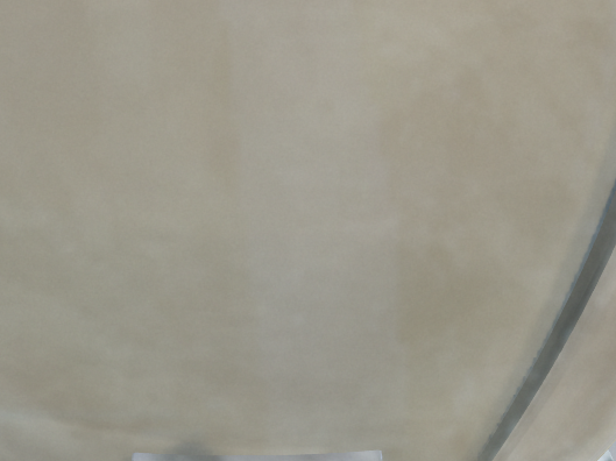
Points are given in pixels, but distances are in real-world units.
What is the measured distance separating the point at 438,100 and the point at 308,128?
1.25 inches

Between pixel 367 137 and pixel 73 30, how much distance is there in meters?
0.073

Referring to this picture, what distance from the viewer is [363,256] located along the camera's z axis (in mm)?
149

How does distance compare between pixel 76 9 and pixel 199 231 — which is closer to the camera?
pixel 76 9

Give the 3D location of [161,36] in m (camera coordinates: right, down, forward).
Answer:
(-0.031, -0.041, 0.104)

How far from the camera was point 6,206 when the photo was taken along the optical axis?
0.424ft

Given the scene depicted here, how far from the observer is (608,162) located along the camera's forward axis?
0.438ft

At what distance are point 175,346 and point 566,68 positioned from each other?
0.146 metres

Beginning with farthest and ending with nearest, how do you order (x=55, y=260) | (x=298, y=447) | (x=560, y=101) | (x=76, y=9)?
(x=298, y=447)
(x=55, y=260)
(x=560, y=101)
(x=76, y=9)

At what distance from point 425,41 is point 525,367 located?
0.480ft

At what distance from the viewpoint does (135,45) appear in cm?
10.4

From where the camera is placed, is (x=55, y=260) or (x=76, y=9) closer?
(x=76, y=9)

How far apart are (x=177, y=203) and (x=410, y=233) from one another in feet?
0.210

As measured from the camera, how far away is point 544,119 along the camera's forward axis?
12.3 cm

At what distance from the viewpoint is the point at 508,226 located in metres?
0.146

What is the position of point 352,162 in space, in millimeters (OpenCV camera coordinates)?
(11, -17, 128)

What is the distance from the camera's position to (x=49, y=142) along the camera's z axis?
0.387 ft

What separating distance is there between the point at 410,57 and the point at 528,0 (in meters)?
0.031

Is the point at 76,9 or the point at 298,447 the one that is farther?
the point at 298,447

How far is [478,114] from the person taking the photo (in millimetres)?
122

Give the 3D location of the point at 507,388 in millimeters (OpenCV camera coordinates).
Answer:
(85, 68, 207)

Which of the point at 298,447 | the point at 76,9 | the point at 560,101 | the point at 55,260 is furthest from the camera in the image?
the point at 298,447

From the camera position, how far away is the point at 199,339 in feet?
0.555
